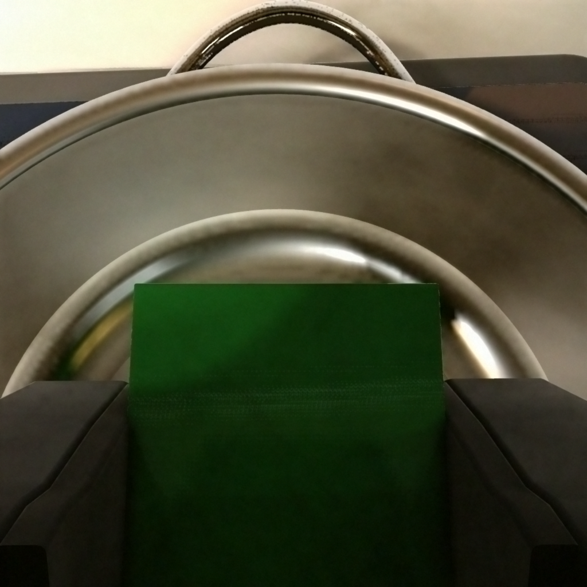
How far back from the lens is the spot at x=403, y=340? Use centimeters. Estimated at 5.7 cm.
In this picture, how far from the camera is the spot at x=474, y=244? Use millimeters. Around 122 mm.
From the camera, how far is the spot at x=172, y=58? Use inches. Around 6.3 in.
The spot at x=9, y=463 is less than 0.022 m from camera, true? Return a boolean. false
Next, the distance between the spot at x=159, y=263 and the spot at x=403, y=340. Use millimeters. Best guess: 89 mm.
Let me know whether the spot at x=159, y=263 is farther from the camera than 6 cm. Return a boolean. true
